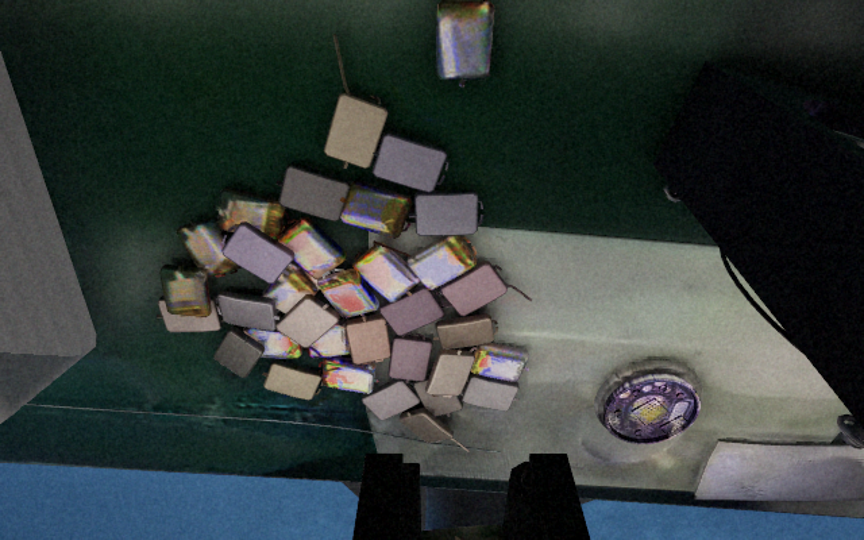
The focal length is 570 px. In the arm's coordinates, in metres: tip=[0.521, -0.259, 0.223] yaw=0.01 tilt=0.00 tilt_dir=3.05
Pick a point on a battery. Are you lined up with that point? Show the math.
Battery: pixel (450, 261)
Where the gripper would land: (449, 200)
Offset right in the picture ≈ 0.001 m
Offset up in the picture ≈ -0.026 m
Picture right, in the arm's axes = (cos(yaw), sin(yaw)) = (cos(0.01), sin(0.01)) = (1.000, 0.010)
Picture up, in the arm's axes = (-sin(yaw), cos(yaw)) = (-0.010, 1.000)
Move = offset right · picture right + offset up · picture up = 0.001 · (1.000, 0.010) + (-0.026) · (-0.010, 1.000) = (0.001, -0.026) m
Goal = tip + move = (0.521, -0.259) + (0.001, -0.026) = (0.522, -0.285) m
Distance to move = √(0.001² + (-0.026)²) = 0.026 m
Lined up (within 0.02 m)? 0.026 ≥ 0.02, so no
